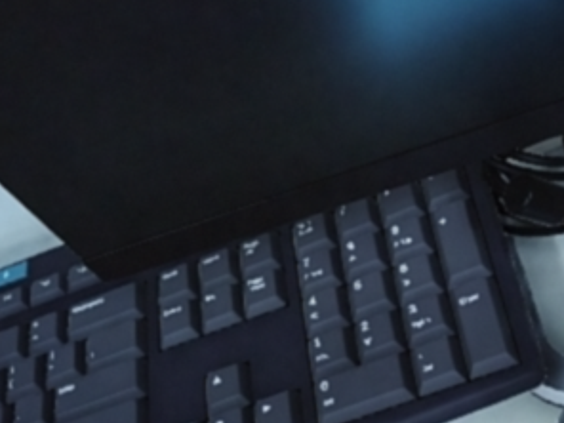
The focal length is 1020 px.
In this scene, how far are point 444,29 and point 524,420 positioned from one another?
15.2cm

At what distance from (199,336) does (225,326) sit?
12mm

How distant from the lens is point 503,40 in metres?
0.291

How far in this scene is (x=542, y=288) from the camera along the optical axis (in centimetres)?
38.6

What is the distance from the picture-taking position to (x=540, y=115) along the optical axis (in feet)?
1.032

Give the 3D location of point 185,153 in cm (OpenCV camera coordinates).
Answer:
(-2.9, -1.8, 32.0)

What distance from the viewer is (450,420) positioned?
1.131ft

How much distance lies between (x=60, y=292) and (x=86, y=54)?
192mm

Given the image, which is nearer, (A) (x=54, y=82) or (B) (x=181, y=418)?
(A) (x=54, y=82)

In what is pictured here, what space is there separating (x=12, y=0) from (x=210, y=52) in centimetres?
5.3

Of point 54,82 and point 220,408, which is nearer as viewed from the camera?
point 54,82

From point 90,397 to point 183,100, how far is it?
0.159 metres

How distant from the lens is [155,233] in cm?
35.0

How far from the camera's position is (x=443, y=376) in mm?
346

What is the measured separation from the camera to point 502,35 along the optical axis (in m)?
0.289

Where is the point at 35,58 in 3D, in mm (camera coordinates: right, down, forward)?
(-67, -42, 287)

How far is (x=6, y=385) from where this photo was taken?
0.440 meters

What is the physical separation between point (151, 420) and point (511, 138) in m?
0.177

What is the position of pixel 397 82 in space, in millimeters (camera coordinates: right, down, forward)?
(34, -38, 302)

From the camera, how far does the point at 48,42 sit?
283 millimetres
